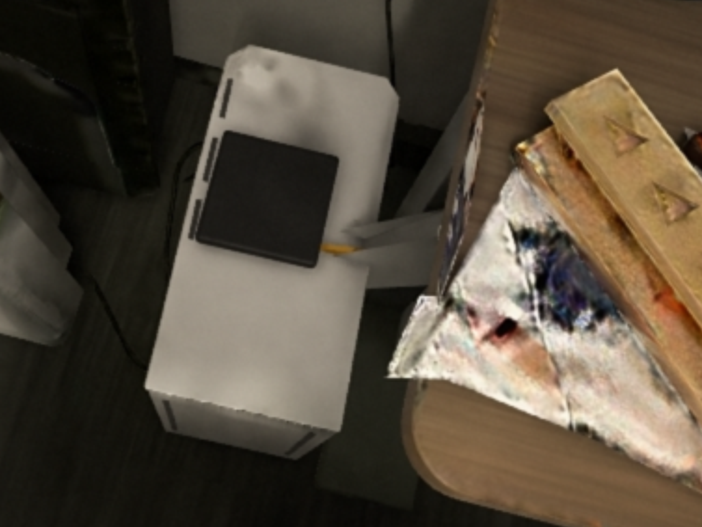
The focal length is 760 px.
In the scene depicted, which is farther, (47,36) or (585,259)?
(47,36)

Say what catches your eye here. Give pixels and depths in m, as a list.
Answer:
- crumpled white sheet (555, 347): 0.454 m

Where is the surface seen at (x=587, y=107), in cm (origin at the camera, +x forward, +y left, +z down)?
(45.8, -13.5, -8.9)

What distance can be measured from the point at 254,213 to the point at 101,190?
20.31 inches

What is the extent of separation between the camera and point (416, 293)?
3.742ft

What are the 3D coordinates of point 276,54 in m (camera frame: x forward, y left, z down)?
(0.913, 0.089, -0.245)

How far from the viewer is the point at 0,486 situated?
1.071 metres

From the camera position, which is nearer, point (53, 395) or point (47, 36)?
point (47, 36)

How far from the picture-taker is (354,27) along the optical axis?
1117 mm

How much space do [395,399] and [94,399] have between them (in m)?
0.467

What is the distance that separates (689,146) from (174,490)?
87.8 cm

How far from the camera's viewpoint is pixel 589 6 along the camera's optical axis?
21.30 inches

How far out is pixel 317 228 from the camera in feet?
2.740

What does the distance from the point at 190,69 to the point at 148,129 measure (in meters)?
0.296

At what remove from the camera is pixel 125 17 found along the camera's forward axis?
813 mm

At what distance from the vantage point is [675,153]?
0.457m

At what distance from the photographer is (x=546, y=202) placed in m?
0.478

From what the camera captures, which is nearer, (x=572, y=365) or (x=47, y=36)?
(x=572, y=365)
